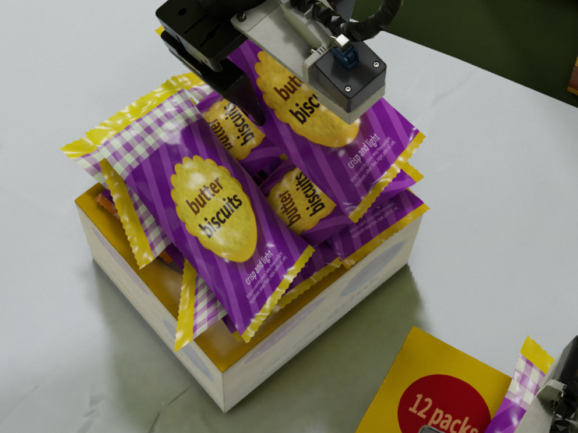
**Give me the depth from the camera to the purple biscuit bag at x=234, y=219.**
Approx. 90.0 cm.

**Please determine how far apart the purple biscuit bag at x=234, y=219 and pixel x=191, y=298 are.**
Approx. 6.3 cm.

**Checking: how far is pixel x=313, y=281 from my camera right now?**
Approx. 93.8 cm.

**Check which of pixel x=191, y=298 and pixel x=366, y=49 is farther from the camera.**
Pixel x=191, y=298.

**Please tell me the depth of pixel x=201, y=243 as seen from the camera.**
Approx. 89.5 cm.

